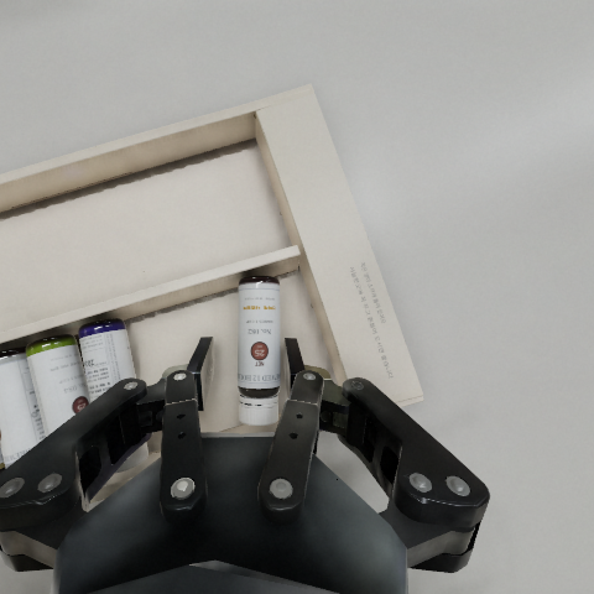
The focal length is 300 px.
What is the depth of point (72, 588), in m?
0.063
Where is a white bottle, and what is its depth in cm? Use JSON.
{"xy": [266, 363], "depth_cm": 15.8}
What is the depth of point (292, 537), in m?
0.072
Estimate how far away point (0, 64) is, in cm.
20.5
